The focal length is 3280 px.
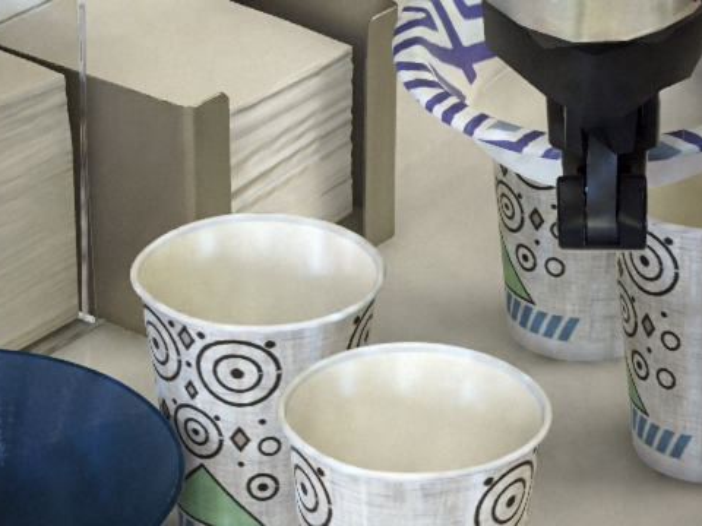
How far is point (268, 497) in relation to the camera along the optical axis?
1.163 m

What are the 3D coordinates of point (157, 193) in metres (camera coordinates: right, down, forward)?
(-0.078, -0.028, 1.315)

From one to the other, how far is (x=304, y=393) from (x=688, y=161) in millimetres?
151

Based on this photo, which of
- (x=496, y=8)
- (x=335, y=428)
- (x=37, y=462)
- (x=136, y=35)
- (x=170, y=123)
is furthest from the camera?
(x=136, y=35)

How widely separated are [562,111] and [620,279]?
0.234 meters

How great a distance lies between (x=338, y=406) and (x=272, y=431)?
48 mm

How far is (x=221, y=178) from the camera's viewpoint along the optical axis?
1.317m

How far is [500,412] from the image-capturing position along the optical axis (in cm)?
110.2

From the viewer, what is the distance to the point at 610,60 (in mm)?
939

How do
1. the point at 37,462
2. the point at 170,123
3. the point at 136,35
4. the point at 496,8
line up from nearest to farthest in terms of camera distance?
the point at 496,8 < the point at 37,462 < the point at 170,123 < the point at 136,35

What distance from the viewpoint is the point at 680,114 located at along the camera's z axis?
1.149 meters

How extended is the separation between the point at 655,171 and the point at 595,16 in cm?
20.7

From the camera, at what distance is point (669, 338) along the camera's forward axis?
122.0 centimetres

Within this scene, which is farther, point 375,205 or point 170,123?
point 375,205

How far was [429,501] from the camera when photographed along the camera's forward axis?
40.97 inches

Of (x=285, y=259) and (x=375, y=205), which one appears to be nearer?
(x=285, y=259)

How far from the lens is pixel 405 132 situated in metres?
1.532

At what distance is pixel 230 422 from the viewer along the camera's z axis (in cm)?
114.5

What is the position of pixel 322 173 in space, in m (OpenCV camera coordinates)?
(-0.012, -0.039, 1.407)

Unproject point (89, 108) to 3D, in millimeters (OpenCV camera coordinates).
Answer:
(-105, -62, 1321)

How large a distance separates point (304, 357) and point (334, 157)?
289 mm

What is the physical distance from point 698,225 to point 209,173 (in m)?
0.196
